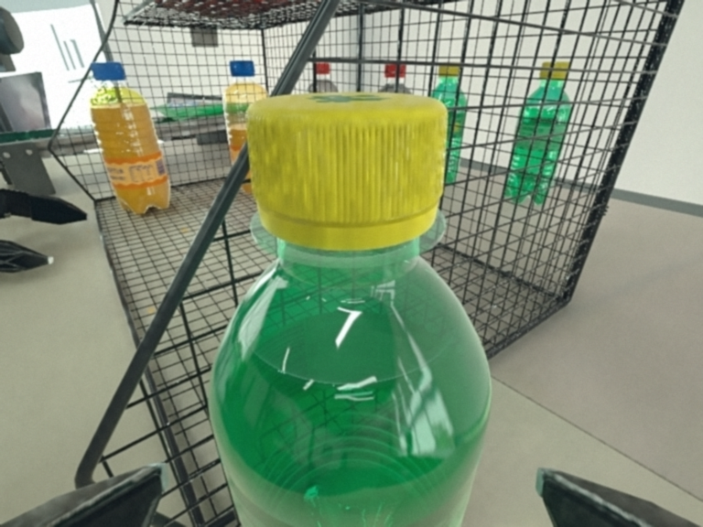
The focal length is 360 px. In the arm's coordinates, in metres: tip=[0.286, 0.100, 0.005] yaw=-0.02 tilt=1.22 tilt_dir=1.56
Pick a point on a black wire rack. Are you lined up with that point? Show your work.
Black wire rack: at (653, 61)
Going straight down, the gripper lands: below the image
Error right in the image ≈ 0.165 m
Error up in the image ≈ 0.186 m
Image right, in the arm's axes = (cos(yaw), sin(yaw)) = (cos(-0.02), sin(-0.02)) = (1.000, -0.020)
Image up, in the arm's axes = (-sin(yaw), cos(yaw)) = (0.020, 1.000)
Move = error right × image right + error up × image up = 0.165 × (1.000, -0.020) + 0.186 × (0.020, 1.000) = (0.169, 0.183) m
Target = tip + move = (0.286, 0.100) + (0.169, 0.183) = (0.455, 0.283) m
Distance to move = √(0.169² + 0.183²) = 0.249 m
Lined up (within 0.02 m)? 0.249 ≥ 0.02, so no
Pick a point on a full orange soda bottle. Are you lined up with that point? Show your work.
Full orange soda bottle: at (128, 161)
Going straight down, the gripper lands: below the image
Error right in the image ≈ -0.250 m
Error up in the image ≈ 0.367 m
Image right, in the arm's axes = (cos(yaw), sin(yaw)) = (cos(-0.02), sin(-0.02)) = (1.000, -0.020)
Image up, in the arm's axes = (-sin(yaw), cos(yaw)) = (0.020, 1.000)
Move = error right × image right + error up × image up = -0.250 × (1.000, -0.020) + 0.367 × (0.020, 1.000) = (-0.243, 0.372) m
Target = tip + move = (0.286, 0.100) + (-0.243, 0.372) = (0.043, 0.472) m
Distance to move = √((-0.243)² + 0.372²) = 0.444 m
Lined up (within 0.02 m)? 0.444 ≥ 0.02, so no
